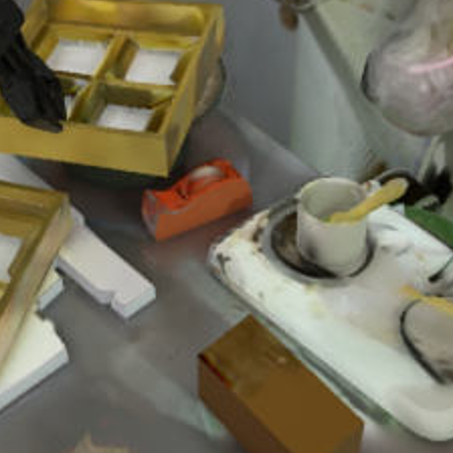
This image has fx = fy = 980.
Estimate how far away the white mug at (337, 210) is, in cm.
115.8
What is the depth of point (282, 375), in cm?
100.3
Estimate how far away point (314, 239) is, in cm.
113.6
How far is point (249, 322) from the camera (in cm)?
105.5
